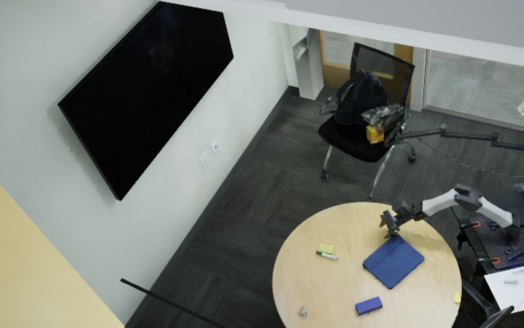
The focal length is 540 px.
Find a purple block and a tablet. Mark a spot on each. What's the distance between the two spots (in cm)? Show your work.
Purple block: at (376, 302), depth ≈ 259.2 cm
Tablet: at (388, 263), depth ≈ 272.9 cm
Offset in the image plane ≈ 18.3 cm
Depth offset = 272.9 − 259.2 = 13.7 cm
Total distance = √(offset in the image plane² + depth offset²) = √(18.3² + 13.7²) = 22.9 cm
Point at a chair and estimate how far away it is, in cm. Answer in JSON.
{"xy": [387, 70], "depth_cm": 350.2}
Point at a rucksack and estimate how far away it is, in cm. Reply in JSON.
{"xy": [367, 85], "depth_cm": 352.6}
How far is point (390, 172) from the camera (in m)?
4.003
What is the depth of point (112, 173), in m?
2.829
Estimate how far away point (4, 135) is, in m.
2.290
